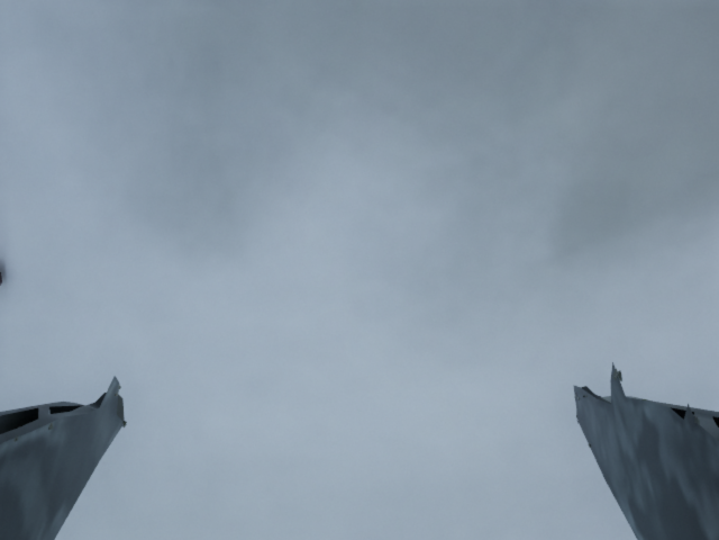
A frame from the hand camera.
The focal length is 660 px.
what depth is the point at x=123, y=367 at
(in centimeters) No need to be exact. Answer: Maybe 16 centimeters.
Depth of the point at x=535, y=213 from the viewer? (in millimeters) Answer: 144 millimeters or so.
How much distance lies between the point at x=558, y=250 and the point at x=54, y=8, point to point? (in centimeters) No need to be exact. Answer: It's about 11 centimeters.
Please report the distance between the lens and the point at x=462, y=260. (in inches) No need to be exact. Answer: The depth is 6 inches.
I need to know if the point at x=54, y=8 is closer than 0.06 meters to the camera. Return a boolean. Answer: False
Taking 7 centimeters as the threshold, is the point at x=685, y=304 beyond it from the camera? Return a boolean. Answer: True
